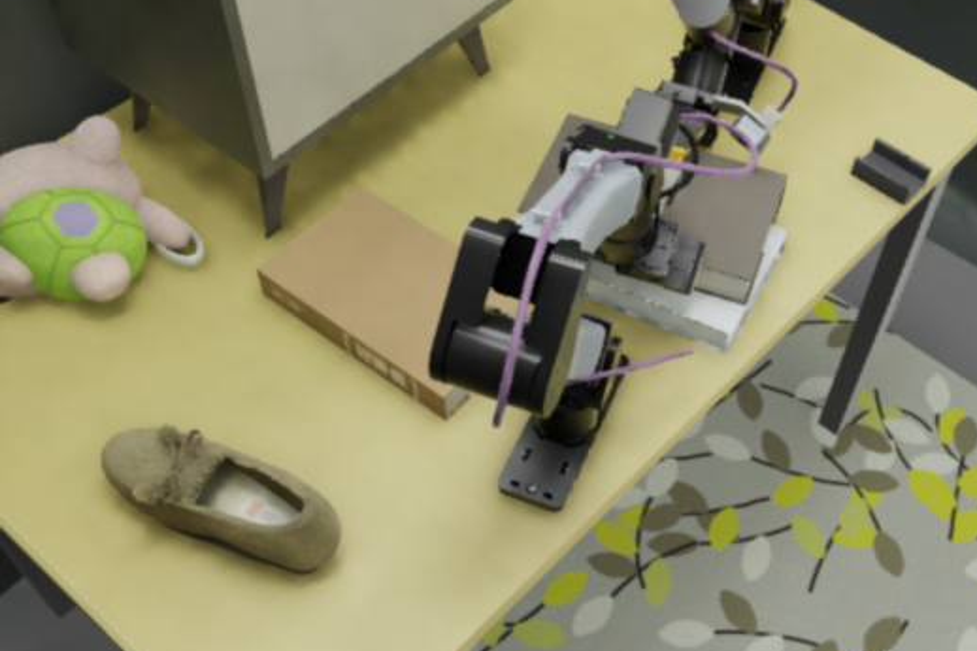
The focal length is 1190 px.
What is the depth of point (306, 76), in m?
1.203
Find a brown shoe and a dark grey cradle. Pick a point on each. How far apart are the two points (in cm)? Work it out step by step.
Brown shoe: pixel (232, 500), depth ≈ 112.1 cm
Dark grey cradle: pixel (900, 185), depth ≈ 141.6 cm
Offset across the image ≈ 78.2 cm
Depth offset = 141.6 - 112.1 = 29.5 cm
Total distance = √(offset across the image² + depth offset²) = √(78.2² + 29.5²) = 83.6 cm
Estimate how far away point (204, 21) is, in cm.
109.9
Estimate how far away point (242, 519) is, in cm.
105.6
